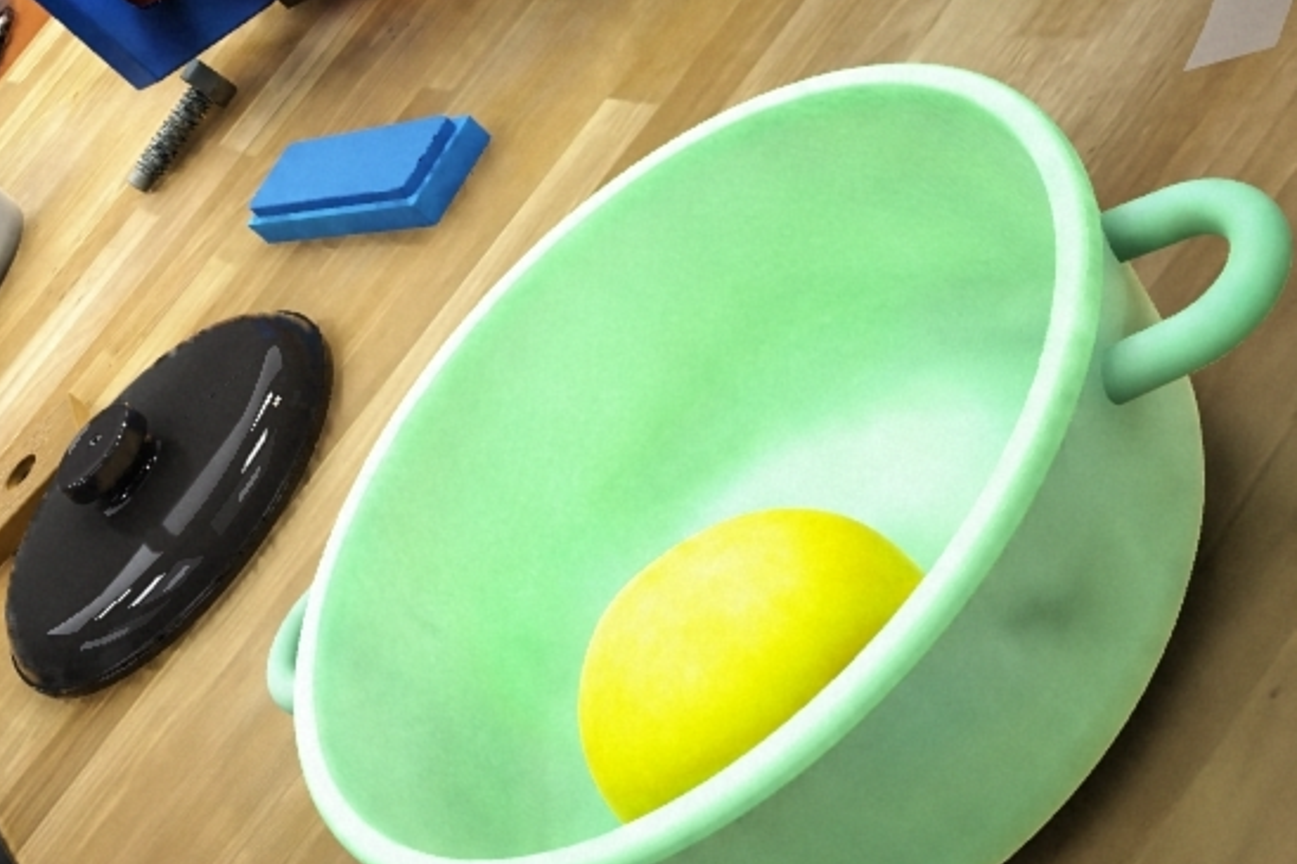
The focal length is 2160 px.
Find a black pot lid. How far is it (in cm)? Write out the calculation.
Pixel: (209, 446)
Edge pixels: (25, 681), (300, 314)
Apparent size = √((300 - 25)² + (681 - 314)²) = 459 px
Real size ≈ 12.2 cm
Depth = focal length · real size / apparent size = 2160 · 12.2 / 459 = 57.4 cm
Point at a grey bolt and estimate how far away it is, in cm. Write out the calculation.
Pixel: (216, 86)
Edge pixels: (138, 188), (216, 71)
Apparent size = √((216 - 138)² + (188 - 71)²) = 141 px
Real size ≈ 5.1 cm
Depth = focal length · real size / apparent size = 2160 · 5.1 / 141 = 78.1 cm
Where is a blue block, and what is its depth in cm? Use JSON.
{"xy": [417, 181], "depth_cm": 58.6}
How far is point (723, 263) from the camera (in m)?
0.403
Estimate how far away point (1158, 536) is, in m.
0.296
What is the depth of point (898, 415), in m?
0.385
